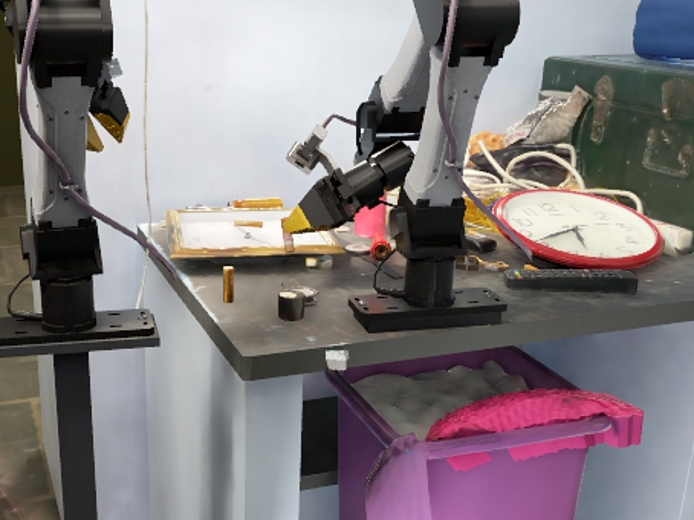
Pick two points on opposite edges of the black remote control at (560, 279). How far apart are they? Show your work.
True size ≈ 18.5 cm
Edges: (503, 278), (637, 282)
Apparent size = √((637 - 503)² + (282 - 278)²) = 134 px
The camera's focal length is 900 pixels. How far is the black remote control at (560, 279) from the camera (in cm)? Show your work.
Distance = focal length · true size / apparent size = 900 · 18.5 / 134 = 124.3 cm
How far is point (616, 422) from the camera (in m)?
1.228
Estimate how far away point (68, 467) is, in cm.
112.0
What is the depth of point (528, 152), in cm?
166.9
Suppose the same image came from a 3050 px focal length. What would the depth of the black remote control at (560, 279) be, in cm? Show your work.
Distance = focal length · true size / apparent size = 3050 · 18.5 / 134 = 421.1 cm
